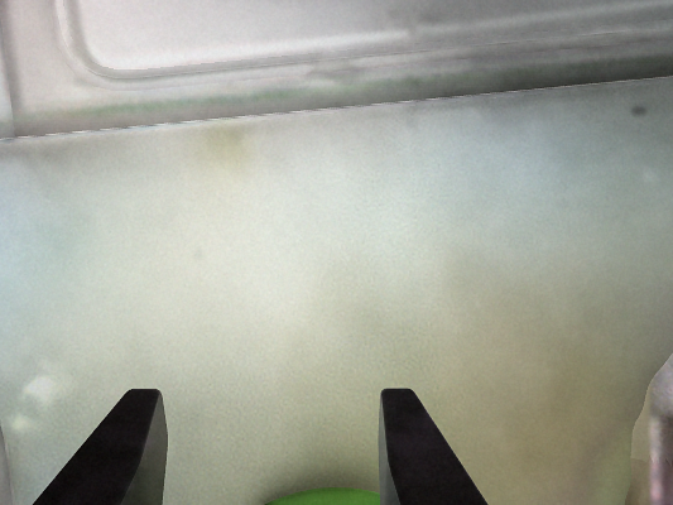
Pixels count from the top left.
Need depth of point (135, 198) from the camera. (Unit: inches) Close to 9.2 in.
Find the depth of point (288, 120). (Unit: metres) 0.237 m from the camera.
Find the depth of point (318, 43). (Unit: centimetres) The depth is 25.0 cm.
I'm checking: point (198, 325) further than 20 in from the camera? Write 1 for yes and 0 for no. 0
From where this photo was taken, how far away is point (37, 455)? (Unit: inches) That's 9.2 in.
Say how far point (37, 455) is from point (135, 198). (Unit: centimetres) 6.9 cm or so.
